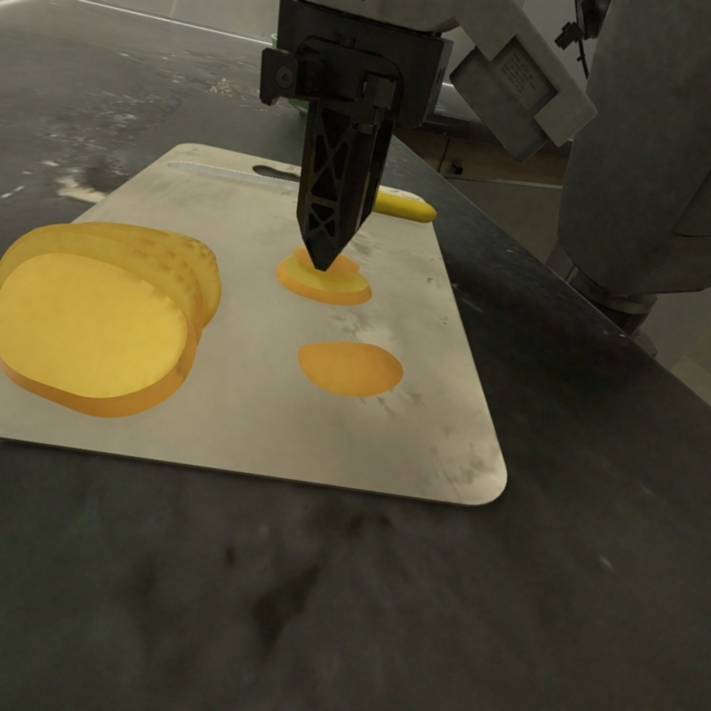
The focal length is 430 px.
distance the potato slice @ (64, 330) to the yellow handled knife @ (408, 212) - 24.4 cm
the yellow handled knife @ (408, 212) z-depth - 31.6 cm
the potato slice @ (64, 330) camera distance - 13.4 cm
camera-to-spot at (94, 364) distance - 13.2 cm
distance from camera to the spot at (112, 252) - 15.3 cm
